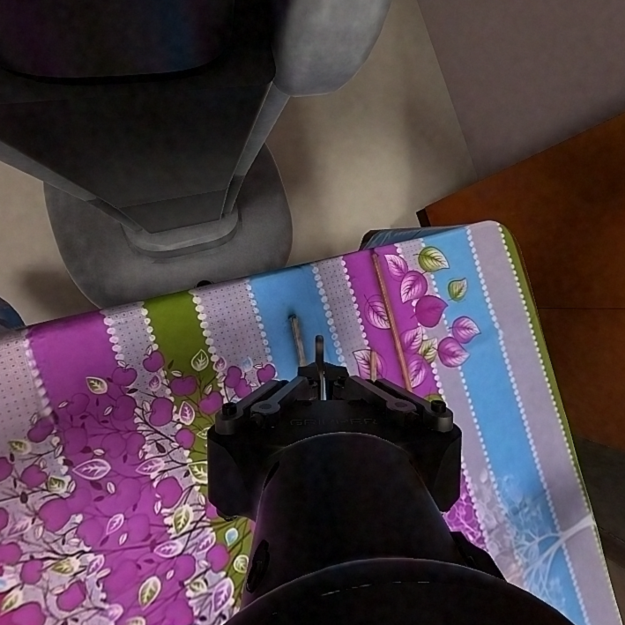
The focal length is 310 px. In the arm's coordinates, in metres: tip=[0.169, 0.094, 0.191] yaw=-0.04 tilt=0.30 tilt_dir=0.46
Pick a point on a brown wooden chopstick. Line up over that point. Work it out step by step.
Brown wooden chopstick: pixel (392, 323)
Going straight down, the gripper lands at: (286, 347)
Gap right in the image: about 0.129 m
Gap up in the image: about 0.025 m
Image right, in the arm's axes = (cos(yaw), sin(yaw)) = (cos(-0.04), sin(-0.04)) = (0.999, -0.040)
Image up, in the arm's axes = (-sin(yaw), cos(yaw)) = (0.040, 0.999)
Move = gap right * image right + gap up * image up = 0.129 * (0.999, -0.040) + 0.025 * (0.040, 0.999) = (0.130, 0.020) m
New position = tip + move = (0.169, 0.094) + (0.130, 0.020) = (0.299, 0.114) m
Distance to move = sqrt(0.130^2 + 0.020^2) = 0.132 m
Lined up to begin with (within 0.02 m)? 0.132 >= 0.02, so no
